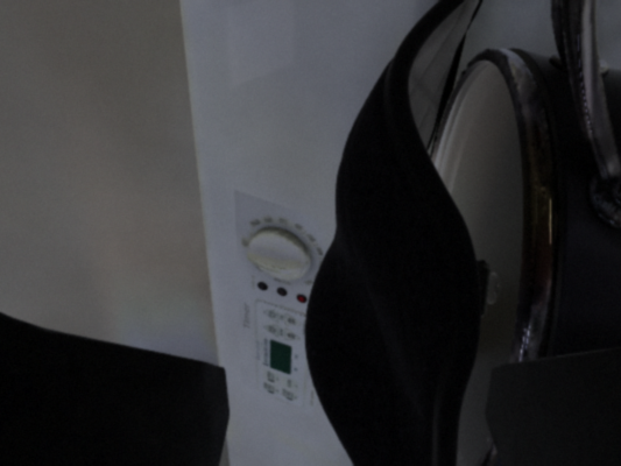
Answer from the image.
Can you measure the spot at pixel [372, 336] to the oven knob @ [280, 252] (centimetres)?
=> Approximately 23.3 centimeters.
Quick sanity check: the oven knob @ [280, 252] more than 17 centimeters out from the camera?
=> yes
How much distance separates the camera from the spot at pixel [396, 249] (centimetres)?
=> The depth is 14.4 centimeters.
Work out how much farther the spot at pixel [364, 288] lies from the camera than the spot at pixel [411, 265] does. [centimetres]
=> By about 4.5 centimeters.
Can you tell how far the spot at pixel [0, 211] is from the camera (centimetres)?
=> The depth is 75.2 centimeters.
